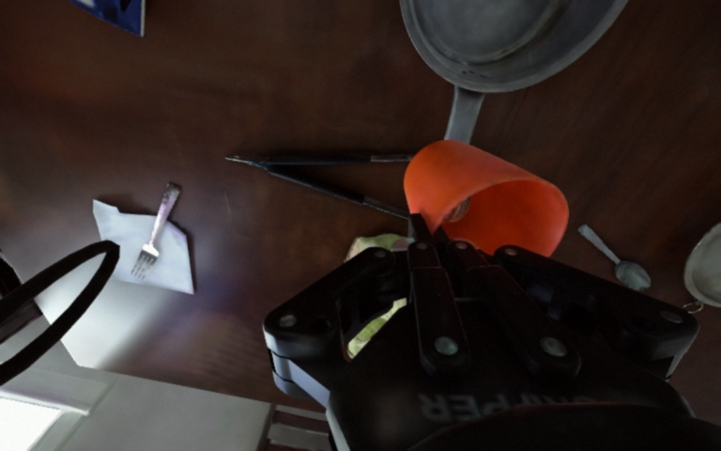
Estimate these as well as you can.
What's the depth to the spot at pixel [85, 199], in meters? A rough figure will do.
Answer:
0.44
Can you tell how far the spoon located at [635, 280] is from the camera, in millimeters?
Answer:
401
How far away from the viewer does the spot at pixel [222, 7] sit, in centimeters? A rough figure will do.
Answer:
29
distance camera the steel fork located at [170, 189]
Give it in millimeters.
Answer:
413
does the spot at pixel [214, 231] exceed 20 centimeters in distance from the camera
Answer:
yes
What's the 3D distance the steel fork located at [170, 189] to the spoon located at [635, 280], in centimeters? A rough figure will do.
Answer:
65
